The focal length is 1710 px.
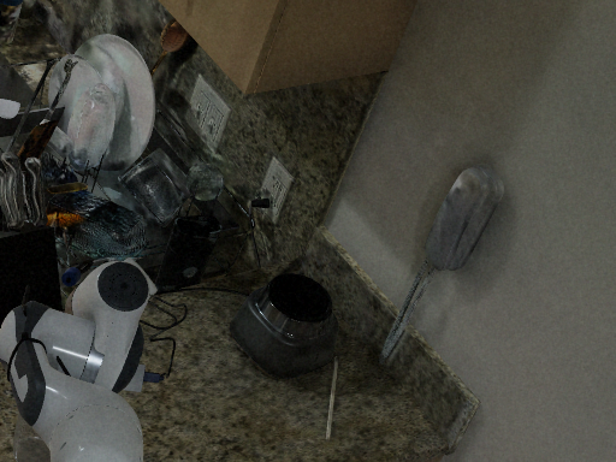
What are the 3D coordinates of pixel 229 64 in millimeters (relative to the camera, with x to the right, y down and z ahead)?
(-130, -275, 2820)

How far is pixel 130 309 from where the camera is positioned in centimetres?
222.8

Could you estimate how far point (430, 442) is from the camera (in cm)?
301.2

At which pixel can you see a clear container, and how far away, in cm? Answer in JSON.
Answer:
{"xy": [155, 189], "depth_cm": 328.0}

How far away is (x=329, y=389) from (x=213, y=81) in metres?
0.705

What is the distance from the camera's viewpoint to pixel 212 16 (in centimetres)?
283.1

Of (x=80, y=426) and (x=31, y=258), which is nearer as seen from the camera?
(x=80, y=426)

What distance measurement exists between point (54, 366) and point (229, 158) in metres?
1.211

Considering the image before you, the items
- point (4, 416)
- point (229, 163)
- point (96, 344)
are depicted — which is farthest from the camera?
point (229, 163)

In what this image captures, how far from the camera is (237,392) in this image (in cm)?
295.2

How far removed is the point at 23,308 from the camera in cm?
221.1

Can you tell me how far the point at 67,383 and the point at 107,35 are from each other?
4.664ft

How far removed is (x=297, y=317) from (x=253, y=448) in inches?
9.88

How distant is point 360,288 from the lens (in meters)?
3.140

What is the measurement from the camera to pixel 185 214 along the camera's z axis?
3.449 meters

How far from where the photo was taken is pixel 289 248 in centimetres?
328.2

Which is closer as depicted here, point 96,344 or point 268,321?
point 96,344

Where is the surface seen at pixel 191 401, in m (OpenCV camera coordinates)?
(-0.197, 0.289, 2.901)
